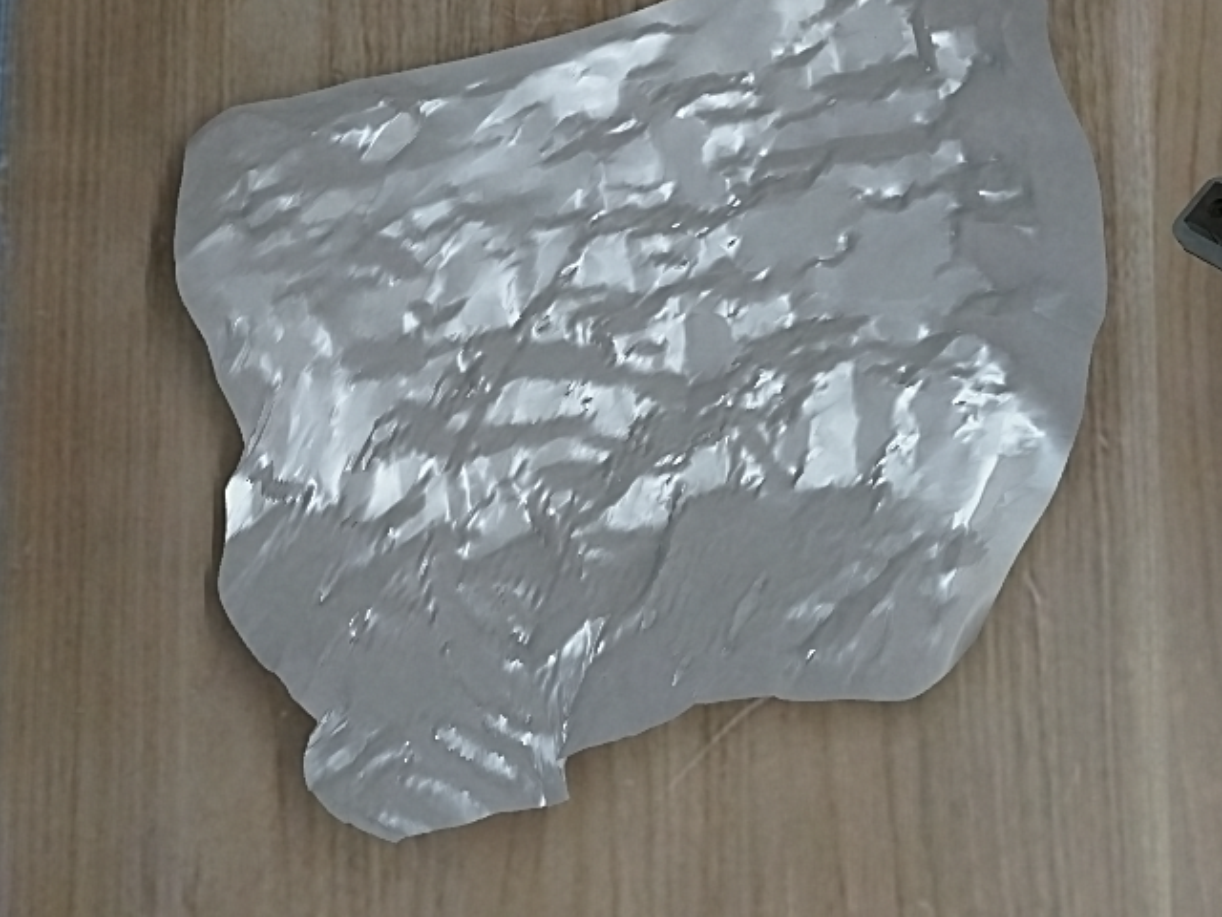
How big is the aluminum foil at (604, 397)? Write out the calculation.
Actual span ≈ 26.5 cm
Endpoints: (225, 502), (1105, 259)
Span in pixels = √((1105 - 225)² + (502 - 259)²) = 913 px
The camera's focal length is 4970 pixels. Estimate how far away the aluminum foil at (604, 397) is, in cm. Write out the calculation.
Distance = focal length · actual span / span in pixels = 4970 · 26.5 / 913 = 144.3 cm
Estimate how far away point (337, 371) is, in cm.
145.9
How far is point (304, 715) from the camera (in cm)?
144.3
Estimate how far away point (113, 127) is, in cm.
151.7
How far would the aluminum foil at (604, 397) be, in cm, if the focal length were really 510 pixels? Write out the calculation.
Distance = focal length · actual span / span in pixels = 510 · 26.5 / 913 = 14.8 cm
